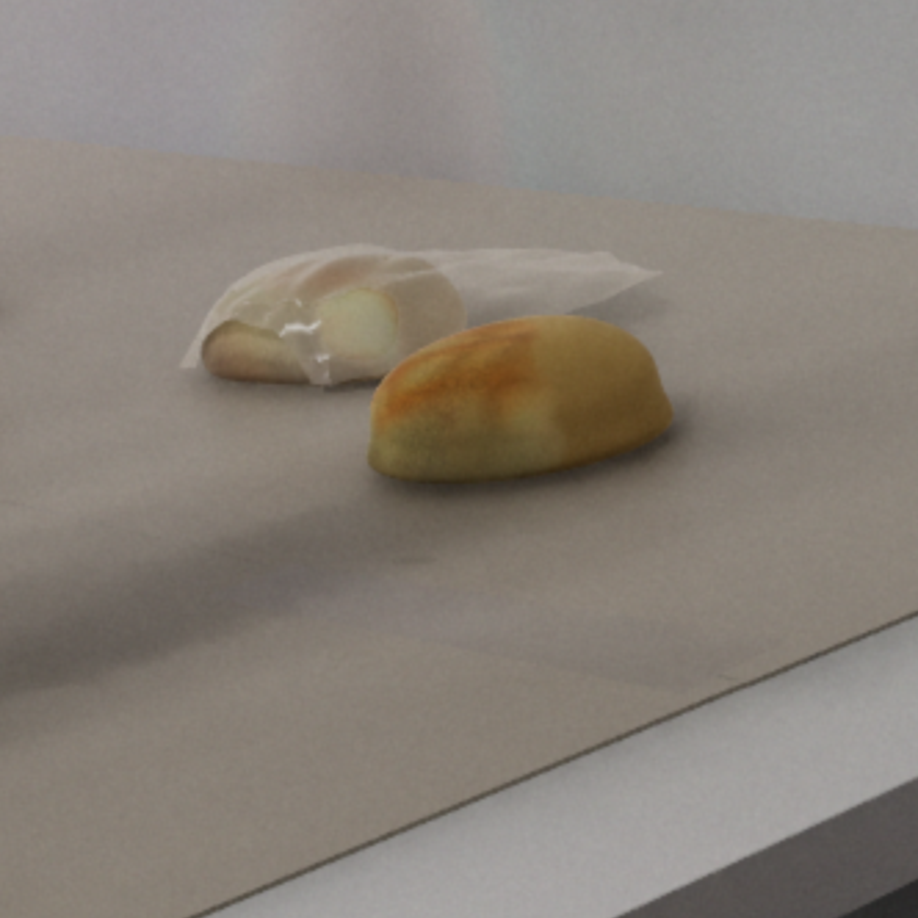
Question: Looking at the yellow bun seen at column 496, row 385, how wide is it?
Answer: 0.09m

Question: How far are the yellow bun seen at column 496, row 385 and the pale bun seen at column 335, row 305 from each other?
Answer: 0.17m

